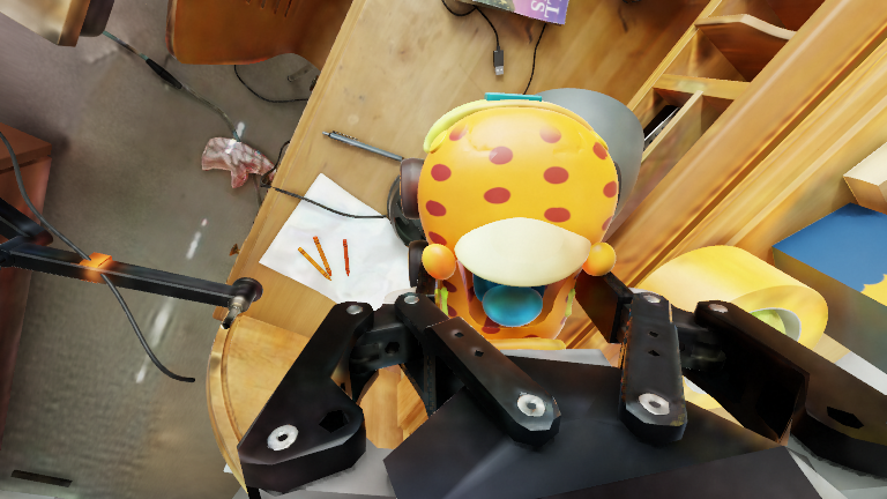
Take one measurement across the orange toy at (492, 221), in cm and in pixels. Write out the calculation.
Actual span ≈ 7.2 cm
Endpoints: (421, 221), (610, 221)
Span in pixels = 610 - 421 = 189 px
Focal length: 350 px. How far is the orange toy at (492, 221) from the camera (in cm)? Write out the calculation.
Distance = focal length · actual span / span in pixels = 350 · 7.2 / 189 = 13.3 cm
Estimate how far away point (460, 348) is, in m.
0.088
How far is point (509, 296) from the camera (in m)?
0.154
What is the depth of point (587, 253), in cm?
13.3
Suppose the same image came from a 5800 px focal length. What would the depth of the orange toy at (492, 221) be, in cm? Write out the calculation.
Distance = focal length · actual span / span in pixels = 5800 · 7.2 / 189 = 221.0 cm
